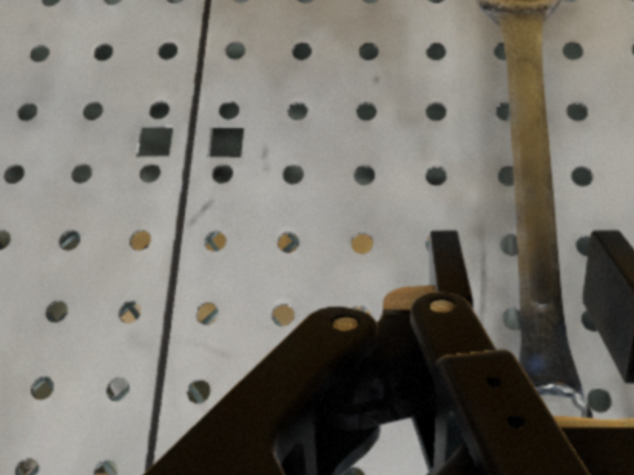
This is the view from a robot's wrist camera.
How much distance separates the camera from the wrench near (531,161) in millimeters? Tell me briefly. 178 mm.
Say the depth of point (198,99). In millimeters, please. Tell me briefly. About 243 mm from the camera.
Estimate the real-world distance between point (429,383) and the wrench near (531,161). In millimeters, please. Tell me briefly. About 85 mm apart.
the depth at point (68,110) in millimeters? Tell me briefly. 249 mm from the camera.
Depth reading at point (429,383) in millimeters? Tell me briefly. It's roughly 122 mm from the lens.
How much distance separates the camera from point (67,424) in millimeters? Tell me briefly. Its depth is about 210 mm.
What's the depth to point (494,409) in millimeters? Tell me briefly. Estimated at 85 mm.
